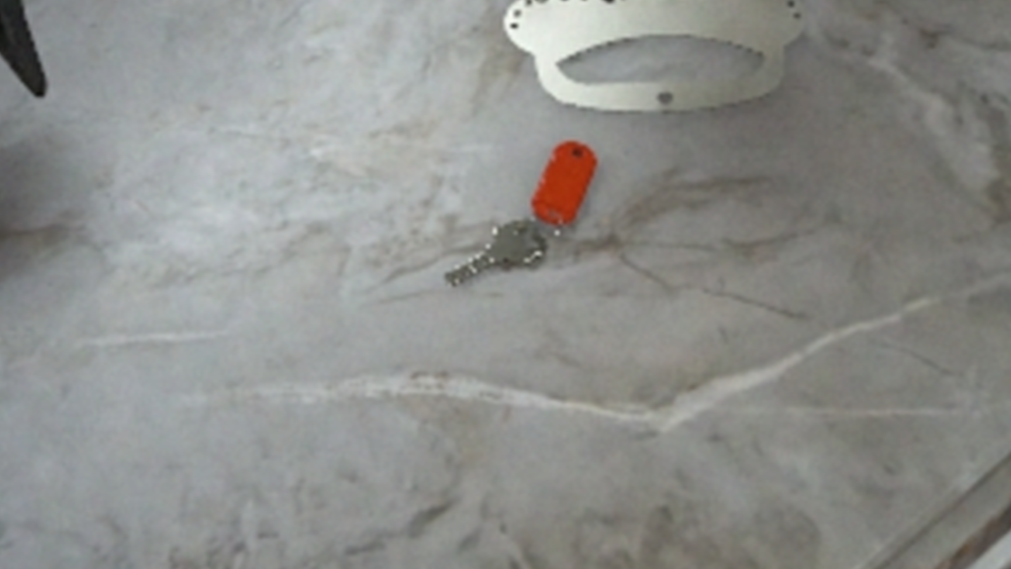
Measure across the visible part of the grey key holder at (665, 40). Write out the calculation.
True span ≈ 13.9 cm
Opposite edges: (534, 62), (806, 18)
Span in the image = √((806 − 534)² + (62 − 18)²) = 276 px
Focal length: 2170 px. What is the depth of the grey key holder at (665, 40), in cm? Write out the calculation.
Depth = focal length × true span / span in the image = 2170 × 13.9 / 276 = 109.3 cm
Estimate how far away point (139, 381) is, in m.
0.955
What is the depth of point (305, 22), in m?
1.085
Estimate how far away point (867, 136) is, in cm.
105.0
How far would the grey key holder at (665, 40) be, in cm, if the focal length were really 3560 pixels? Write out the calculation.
Depth = focal length × true span / span in the image = 3560 × 13.9 / 276 = 179.3 cm
